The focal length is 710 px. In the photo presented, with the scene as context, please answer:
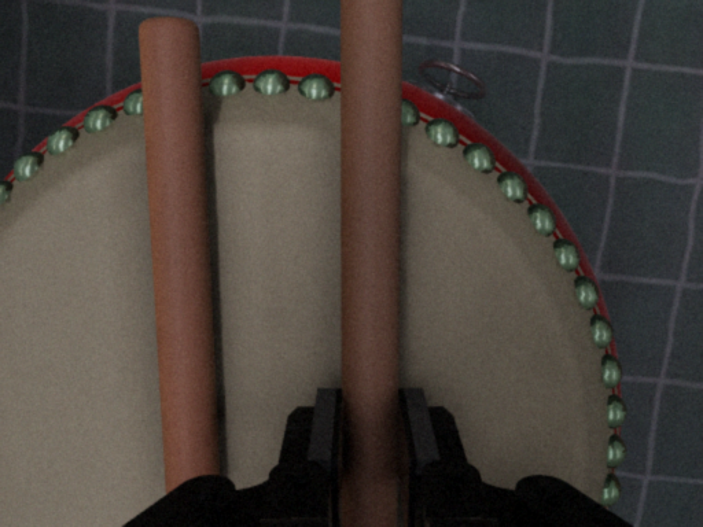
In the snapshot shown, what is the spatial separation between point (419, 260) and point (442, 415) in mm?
43

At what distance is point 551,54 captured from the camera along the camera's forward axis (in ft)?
1.050

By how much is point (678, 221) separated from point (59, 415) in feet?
0.898

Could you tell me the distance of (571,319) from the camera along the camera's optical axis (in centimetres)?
20.3

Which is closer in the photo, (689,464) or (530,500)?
(530,500)

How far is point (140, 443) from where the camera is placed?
0.207 meters

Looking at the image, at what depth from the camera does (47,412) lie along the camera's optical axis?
0.676 feet

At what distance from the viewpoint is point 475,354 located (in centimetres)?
20.0

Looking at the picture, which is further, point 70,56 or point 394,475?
point 70,56

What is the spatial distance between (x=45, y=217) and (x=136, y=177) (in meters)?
0.028

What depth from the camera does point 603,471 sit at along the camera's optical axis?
0.706 ft

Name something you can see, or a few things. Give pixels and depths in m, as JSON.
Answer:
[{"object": "wooden drumstick", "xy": [180, 192], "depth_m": 0.181}]

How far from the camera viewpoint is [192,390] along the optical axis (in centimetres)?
18.9

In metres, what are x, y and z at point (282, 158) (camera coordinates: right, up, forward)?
(-0.019, 0.028, 0.193)

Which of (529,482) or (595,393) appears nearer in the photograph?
(529,482)

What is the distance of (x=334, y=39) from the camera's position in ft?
1.047

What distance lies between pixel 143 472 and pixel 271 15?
0.205 metres

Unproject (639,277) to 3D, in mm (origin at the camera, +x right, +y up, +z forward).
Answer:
(134, -7, 332)
